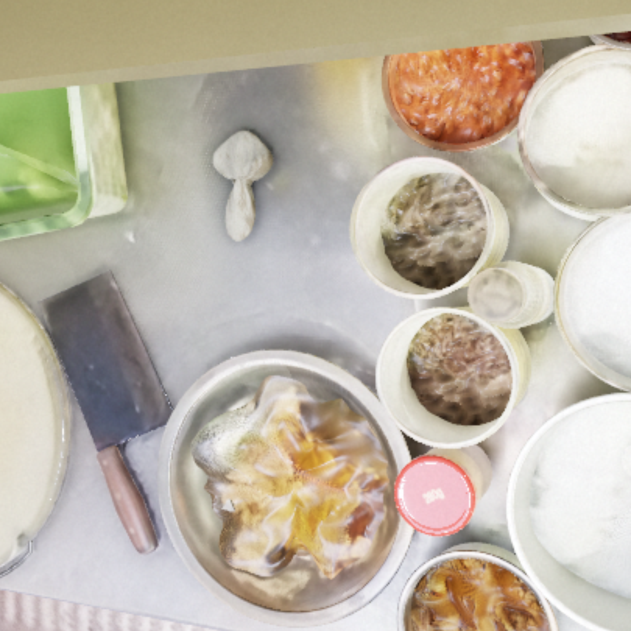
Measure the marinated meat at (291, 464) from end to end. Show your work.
Physical size ~ 20.0 cm
Edges: (266, 378), (323, 572)
Size in the image = sqrt((323 - 266)**2 + (572 - 378)**2) = 202 px
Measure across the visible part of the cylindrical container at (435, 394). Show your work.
Physical size ~ 11.7 cm
Edges: (381, 346), (515, 406)
Size in the image = sqrt((515 - 381)**2 + (406 - 346)**2) = 147 px
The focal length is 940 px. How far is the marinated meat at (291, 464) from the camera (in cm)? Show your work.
Depth = focal length * physical size / size in the image = 940 * 20.0 / 202 = 93.1 cm
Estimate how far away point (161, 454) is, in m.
0.975
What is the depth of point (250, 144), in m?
0.978
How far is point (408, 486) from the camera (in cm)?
78.5
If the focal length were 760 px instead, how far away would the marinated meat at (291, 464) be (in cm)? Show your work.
Depth = focal length * physical size / size in the image = 760 * 20.0 / 202 = 75.2 cm
